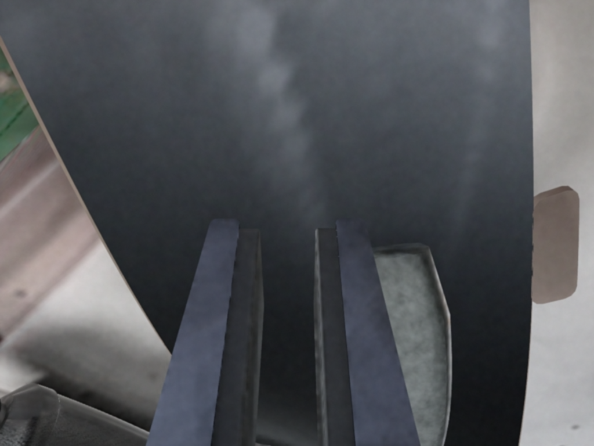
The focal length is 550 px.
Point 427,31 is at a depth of 122 mm.
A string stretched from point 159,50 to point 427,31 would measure 60 mm.
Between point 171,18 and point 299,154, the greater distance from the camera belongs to point 299,154.
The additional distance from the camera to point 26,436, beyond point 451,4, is 52 mm.
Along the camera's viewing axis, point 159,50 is 98 mm out.
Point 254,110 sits 114 mm from the camera.
